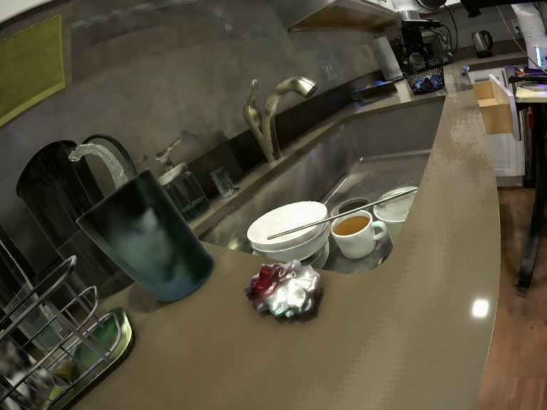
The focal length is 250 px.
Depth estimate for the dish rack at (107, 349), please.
19.4 cm
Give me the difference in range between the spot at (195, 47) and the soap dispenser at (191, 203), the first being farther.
9.7 cm
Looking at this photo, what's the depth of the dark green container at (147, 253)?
23.5 cm
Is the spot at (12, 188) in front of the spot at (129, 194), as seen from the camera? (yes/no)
No
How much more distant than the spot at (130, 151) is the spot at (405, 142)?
25.0 cm
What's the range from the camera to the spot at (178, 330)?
21.9 cm
